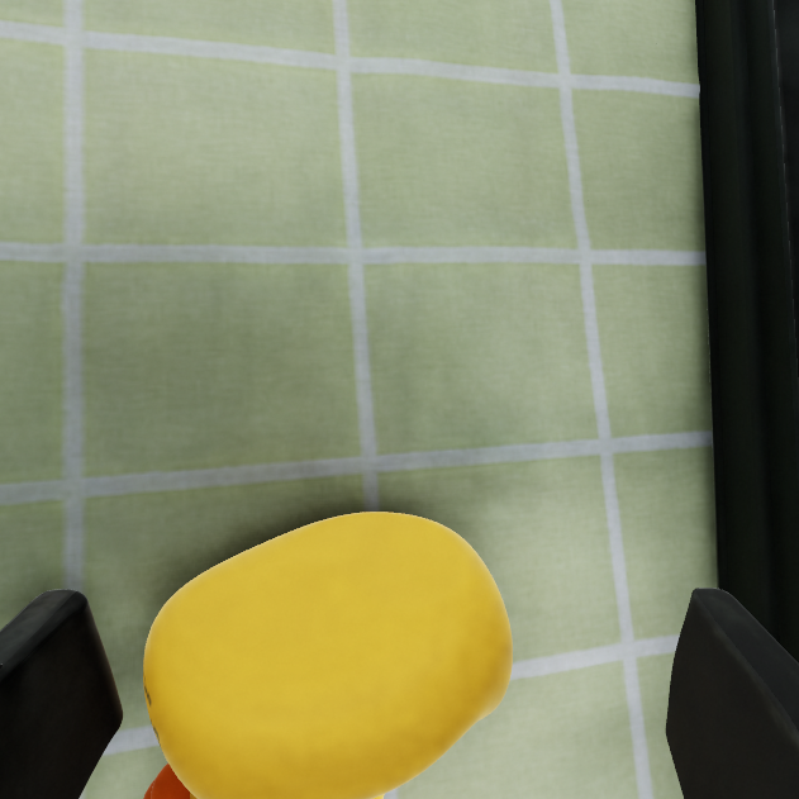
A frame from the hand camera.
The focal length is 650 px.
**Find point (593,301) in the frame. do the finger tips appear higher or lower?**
lower

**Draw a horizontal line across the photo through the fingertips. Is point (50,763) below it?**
yes

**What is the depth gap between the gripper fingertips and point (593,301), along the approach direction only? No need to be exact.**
~0.07 m

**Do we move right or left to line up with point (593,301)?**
right

